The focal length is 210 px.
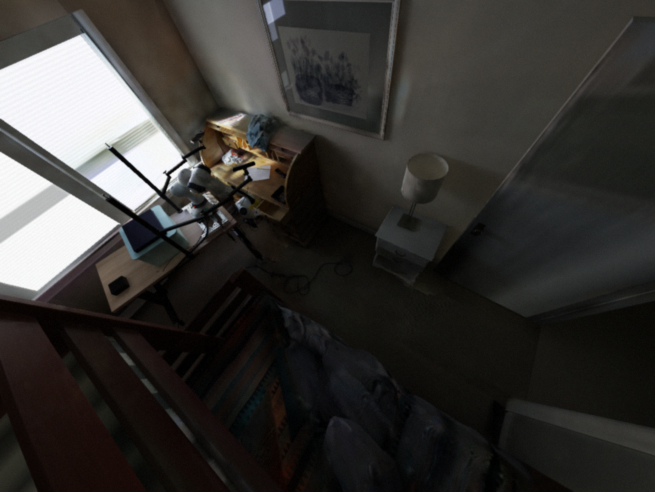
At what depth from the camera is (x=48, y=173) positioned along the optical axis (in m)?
1.571

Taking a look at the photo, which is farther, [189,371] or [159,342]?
[189,371]

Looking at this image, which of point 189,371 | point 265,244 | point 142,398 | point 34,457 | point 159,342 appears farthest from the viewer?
point 265,244

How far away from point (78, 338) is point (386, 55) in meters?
1.868

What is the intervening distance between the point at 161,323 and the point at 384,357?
248.3cm

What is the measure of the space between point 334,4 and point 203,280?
2.781 m

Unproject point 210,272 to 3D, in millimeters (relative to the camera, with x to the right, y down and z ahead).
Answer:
(-1477, 336, 2705)

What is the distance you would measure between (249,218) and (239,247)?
973 mm

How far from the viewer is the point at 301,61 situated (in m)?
1.446

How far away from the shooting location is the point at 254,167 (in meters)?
2.406

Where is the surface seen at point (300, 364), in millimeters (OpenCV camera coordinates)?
(-188, 840, 1513)

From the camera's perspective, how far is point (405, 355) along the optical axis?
6.609 feet

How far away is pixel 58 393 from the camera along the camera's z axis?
1.792 feet

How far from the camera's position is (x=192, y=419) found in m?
0.755

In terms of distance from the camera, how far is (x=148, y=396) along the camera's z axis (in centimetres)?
73.2

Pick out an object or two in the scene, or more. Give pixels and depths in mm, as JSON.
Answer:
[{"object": "bedside lamp", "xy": [428, 176], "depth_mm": 1577}, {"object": "plastic storage tub", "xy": [160, 252], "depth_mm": 1810}, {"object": "blue cloth", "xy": [258, 125], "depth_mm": 1927}, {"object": "bedside drawer", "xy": [389, 255], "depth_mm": 2047}]

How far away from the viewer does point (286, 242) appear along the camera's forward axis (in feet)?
9.156

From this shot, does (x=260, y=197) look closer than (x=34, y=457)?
No
